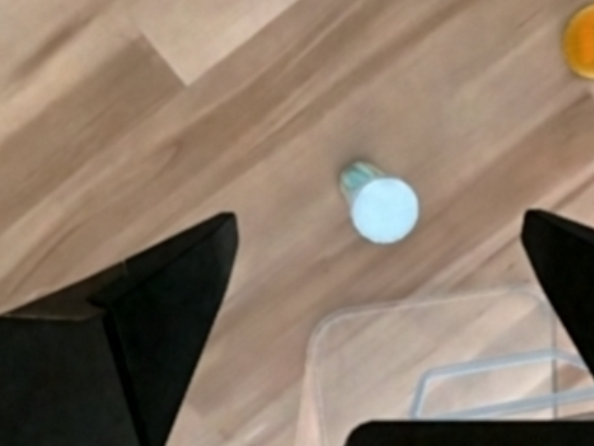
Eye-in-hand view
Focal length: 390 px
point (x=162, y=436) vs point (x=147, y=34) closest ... Point (x=162, y=436)
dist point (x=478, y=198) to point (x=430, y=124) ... 5.1 cm
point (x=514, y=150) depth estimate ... 19.9 cm
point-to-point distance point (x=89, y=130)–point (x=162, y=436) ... 16.4 cm
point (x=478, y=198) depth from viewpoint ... 20.8 cm
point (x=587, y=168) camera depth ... 20.2 cm
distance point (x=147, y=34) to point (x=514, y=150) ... 20.3 cm
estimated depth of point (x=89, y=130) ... 20.0 cm
